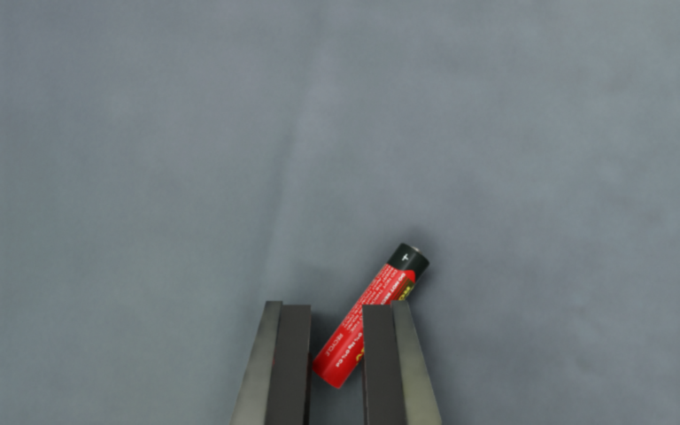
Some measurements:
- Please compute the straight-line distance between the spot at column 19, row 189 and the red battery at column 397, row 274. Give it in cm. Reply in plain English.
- Best guess: 13.8 centimeters.
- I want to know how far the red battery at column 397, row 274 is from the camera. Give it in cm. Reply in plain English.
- That's 15.8 centimeters.
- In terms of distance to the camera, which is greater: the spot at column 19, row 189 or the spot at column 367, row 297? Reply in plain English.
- The spot at column 19, row 189, by depth.
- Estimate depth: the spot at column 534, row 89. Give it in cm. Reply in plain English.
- 18.8 centimeters or so.
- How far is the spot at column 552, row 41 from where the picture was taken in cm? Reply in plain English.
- I'd estimate 19.2 centimeters.
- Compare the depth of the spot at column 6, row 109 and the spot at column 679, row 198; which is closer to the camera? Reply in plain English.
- Closer: the spot at column 679, row 198
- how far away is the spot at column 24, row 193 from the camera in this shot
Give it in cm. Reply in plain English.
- About 20.1 centimeters from the camera.
